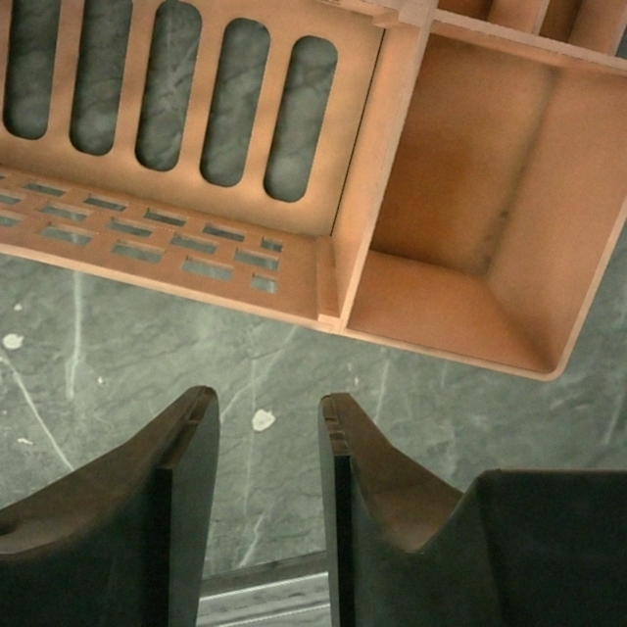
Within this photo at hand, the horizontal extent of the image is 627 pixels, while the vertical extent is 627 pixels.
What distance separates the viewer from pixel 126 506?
8.7cm

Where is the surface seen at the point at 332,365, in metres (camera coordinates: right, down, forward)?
(0.008, 0.022, 0.299)

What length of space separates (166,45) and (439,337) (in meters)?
0.141

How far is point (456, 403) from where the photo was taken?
1.000 feet

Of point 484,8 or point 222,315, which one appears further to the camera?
point 222,315

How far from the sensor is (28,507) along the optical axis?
0.266ft

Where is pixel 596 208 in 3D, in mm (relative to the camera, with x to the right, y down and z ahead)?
(77, -29, 198)

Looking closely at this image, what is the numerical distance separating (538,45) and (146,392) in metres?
0.205

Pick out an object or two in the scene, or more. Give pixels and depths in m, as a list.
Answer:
- orange file organizer rack (424,218): 0.272 m

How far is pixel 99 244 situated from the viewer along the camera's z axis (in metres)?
0.206

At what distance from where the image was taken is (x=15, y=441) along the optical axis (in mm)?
312

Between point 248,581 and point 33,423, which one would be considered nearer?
point 33,423

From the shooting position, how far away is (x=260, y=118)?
0.258m

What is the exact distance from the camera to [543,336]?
21.3 cm

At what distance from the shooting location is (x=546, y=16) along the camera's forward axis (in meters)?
0.246

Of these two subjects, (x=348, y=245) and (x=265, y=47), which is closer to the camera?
(x=348, y=245)

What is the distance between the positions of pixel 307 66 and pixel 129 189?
78 millimetres

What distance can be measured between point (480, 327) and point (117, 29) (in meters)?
0.160
